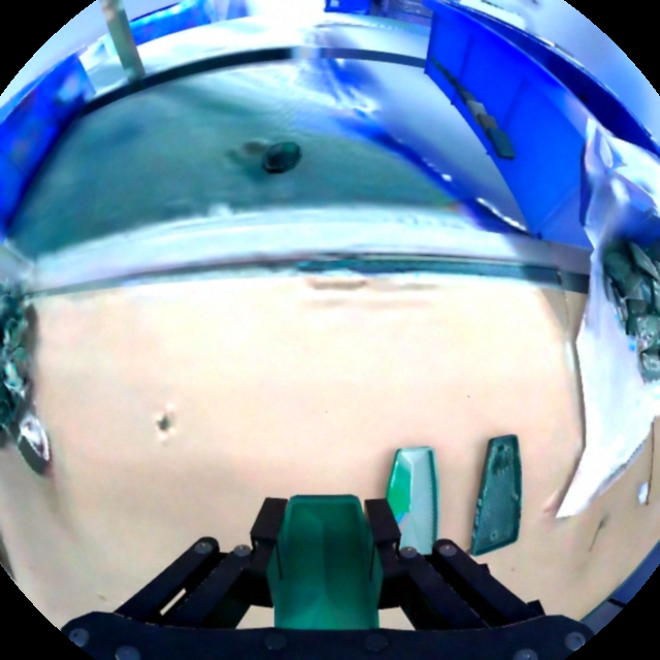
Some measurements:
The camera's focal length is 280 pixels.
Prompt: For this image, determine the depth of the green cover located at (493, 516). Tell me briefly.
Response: From the viewpoint of this photo, the green cover located at (493, 516) is 12.9cm away.

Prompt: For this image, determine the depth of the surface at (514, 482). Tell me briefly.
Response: From the viewpoint of this photo, the surface at (514, 482) is 13.4cm away.

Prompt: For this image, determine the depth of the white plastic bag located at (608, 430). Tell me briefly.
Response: From the viewpoint of this photo, the white plastic bag located at (608, 430) is 14.3cm away.

